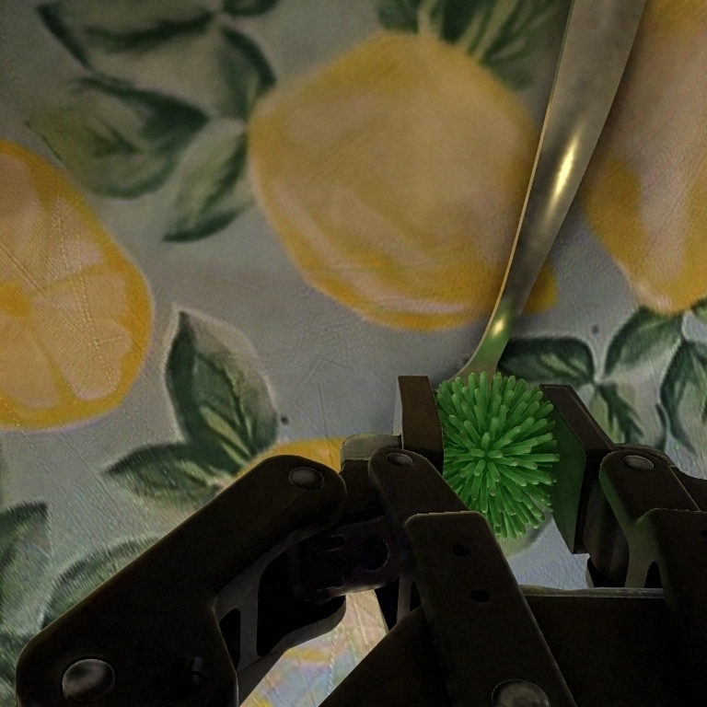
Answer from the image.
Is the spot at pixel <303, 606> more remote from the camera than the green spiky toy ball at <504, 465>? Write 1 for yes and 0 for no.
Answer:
0
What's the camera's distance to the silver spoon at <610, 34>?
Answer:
The estimated depth of the silver spoon at <610, 34> from the camera is 15.4 centimeters.
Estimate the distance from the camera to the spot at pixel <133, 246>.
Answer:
The spot at pixel <133, 246> sits 17.9 centimeters from the camera.
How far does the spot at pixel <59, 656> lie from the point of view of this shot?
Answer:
From the lens, the spot at pixel <59, 656> is about 8.0 centimeters away.
